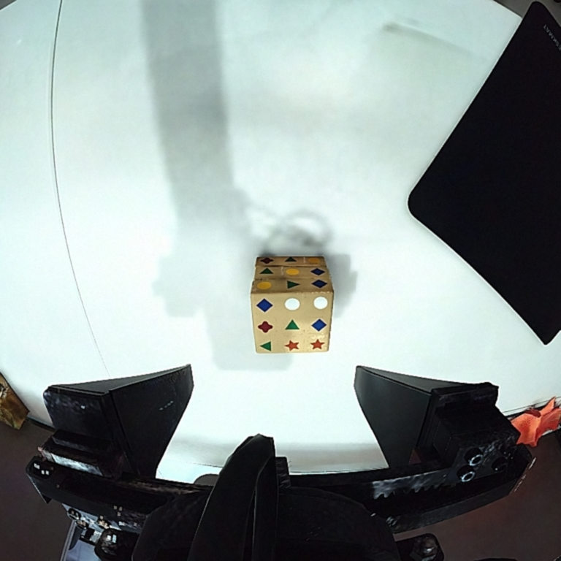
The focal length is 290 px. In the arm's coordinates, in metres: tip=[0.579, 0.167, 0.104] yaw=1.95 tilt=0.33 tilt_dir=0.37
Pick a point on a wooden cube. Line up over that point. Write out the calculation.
Wooden cube: at (284, 324)
Going straight down, the gripper lands at: (276, 309)
Gap right in the image ≈ 0.006 m
Gap up in the image ≈ -0.013 m
Image right, in the arm's axes = (cos(yaw), sin(yaw)) = (cos(1.95), sin(1.95)) = (-0.370, 0.929)
Image up, in the arm's axes = (-sin(yaw), cos(yaw)) = (-0.929, -0.370)
Move = gap right * image right + gap up * image up = 0.006 * (-0.370, 0.929) + (-0.013) * (-0.929, -0.370) = (0.010, 0.010) m
Goal = tip + move = (0.579, 0.167) + (0.010, 0.010) = (0.589, 0.177) m
Distance to move = sqrt(0.010^2 + 0.010^2) = 0.014 m
Lined up already (within 0.02 m)? 0.014 < 0.02, so yes
